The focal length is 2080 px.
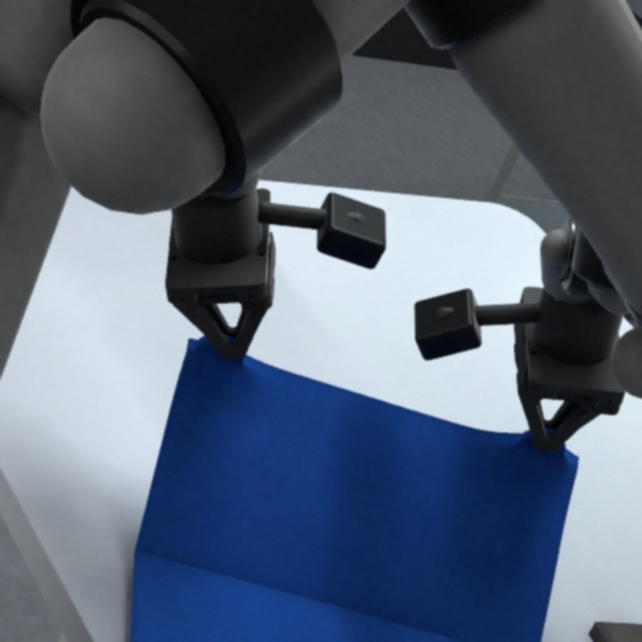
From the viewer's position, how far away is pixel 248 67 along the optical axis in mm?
806

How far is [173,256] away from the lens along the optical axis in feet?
4.44

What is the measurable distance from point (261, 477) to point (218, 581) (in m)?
0.08

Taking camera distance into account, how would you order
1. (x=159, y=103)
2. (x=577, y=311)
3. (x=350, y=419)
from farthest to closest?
(x=350, y=419) → (x=577, y=311) → (x=159, y=103)

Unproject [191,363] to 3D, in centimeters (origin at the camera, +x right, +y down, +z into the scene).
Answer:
(-8.9, 2.9, 142.6)

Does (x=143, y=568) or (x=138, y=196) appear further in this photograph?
(x=143, y=568)

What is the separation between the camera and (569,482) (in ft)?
4.91

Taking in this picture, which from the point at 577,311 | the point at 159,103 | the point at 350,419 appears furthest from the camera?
the point at 350,419

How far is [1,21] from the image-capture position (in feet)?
2.85

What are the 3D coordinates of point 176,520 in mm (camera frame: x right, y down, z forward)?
(-98, 135, 1407)

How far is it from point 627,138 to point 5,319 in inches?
11.84

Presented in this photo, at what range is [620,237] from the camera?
0.94 m

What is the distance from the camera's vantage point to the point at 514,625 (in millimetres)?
1467

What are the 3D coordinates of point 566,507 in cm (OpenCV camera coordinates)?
(17.6, 13.4, 149.6)

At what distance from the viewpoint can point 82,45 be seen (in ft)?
2.67

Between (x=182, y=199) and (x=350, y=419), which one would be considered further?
(x=350, y=419)

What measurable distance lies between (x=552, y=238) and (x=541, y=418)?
17.6 centimetres

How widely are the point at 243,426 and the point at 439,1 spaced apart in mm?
594

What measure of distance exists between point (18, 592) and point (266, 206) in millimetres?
1339

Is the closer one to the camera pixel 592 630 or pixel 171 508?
pixel 171 508

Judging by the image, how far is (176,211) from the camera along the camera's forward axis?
1332 mm

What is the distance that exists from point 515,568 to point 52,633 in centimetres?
117.4

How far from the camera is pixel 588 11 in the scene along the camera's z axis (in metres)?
0.89
